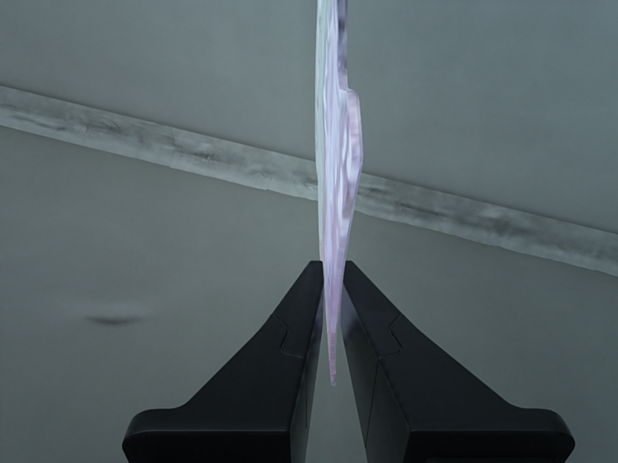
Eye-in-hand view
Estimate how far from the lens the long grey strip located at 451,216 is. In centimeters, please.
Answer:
32.0 cm
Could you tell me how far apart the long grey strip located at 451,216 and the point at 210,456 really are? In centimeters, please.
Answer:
26.5 cm
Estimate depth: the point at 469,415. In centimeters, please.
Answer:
8.2 cm
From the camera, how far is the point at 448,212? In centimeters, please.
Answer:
31.9 cm
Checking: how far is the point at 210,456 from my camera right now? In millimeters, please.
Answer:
84 mm
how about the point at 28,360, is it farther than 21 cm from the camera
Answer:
Yes
